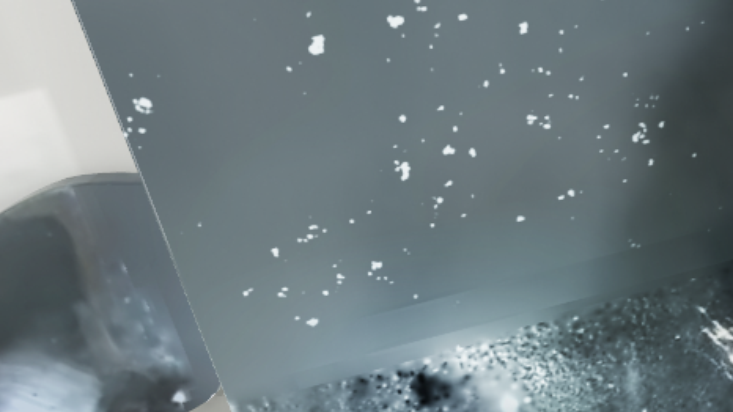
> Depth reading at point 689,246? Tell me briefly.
About 26.6 centimeters.
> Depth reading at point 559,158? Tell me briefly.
It's about 25.4 centimeters away.
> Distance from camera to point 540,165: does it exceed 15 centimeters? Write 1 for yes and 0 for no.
1
